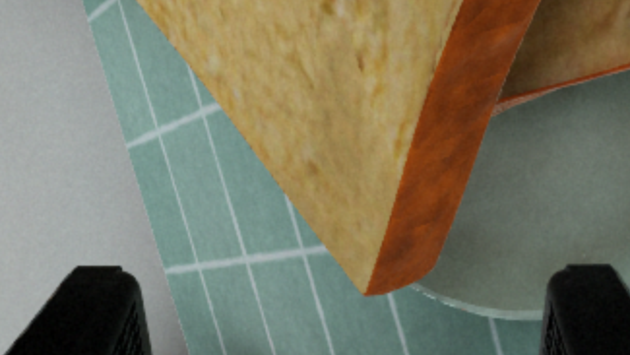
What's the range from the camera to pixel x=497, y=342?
Depth: 9.7 inches.
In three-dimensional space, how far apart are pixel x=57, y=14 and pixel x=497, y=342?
Roughly 9.2 inches in a straight line.
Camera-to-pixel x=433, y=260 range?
Pixel x=433, y=260 sits about 7.5 inches away.
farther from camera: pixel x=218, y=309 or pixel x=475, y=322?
The farther one is pixel x=218, y=309.
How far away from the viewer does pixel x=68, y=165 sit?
It's about 16.1 inches away.
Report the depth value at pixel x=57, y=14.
16.3 inches from the camera.
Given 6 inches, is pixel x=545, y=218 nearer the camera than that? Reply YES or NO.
NO
